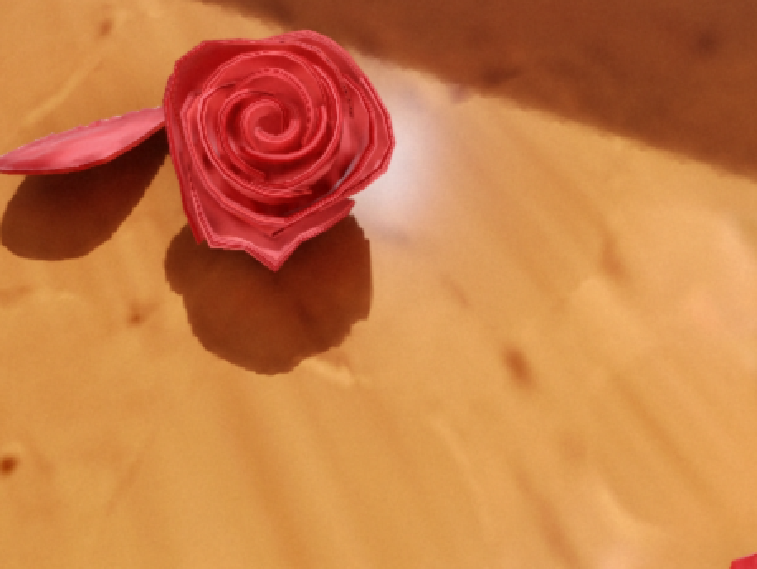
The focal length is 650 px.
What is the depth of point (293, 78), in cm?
8.6
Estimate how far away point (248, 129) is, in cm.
8.7
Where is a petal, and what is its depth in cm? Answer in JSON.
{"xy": [58, 159], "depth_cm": 10.1}
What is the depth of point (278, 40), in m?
0.090
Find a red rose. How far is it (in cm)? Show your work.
Location: (243, 131)
Endpoints: (196, 46), (332, 224)
Apparent size = sqrt((332 - 196)^2 + (224 - 46)^2) = 224 px
Physical size: about 3.1 cm
Depth = focal length * physical size / apparent size = 650 * 3.1 / 224 = 9.0 cm
